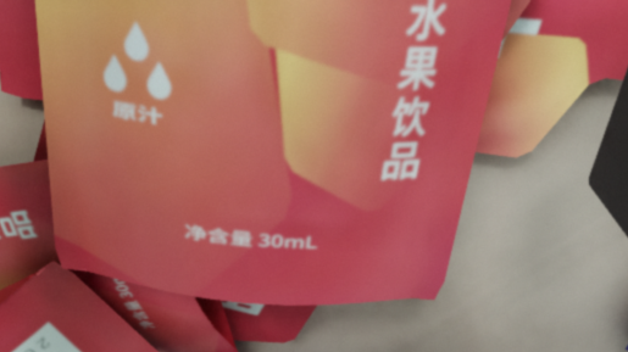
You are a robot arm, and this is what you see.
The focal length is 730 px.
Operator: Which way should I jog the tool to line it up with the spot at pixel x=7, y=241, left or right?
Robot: Confirmed: left.
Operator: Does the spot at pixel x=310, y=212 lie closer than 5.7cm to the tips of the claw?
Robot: yep
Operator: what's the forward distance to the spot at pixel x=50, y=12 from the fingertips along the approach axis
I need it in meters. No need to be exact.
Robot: Close to 0.02m.
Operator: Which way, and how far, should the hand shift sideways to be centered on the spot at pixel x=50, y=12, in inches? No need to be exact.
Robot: Close to 1in to the left.
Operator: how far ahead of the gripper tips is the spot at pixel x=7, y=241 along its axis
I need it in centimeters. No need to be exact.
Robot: Approx. 3cm.
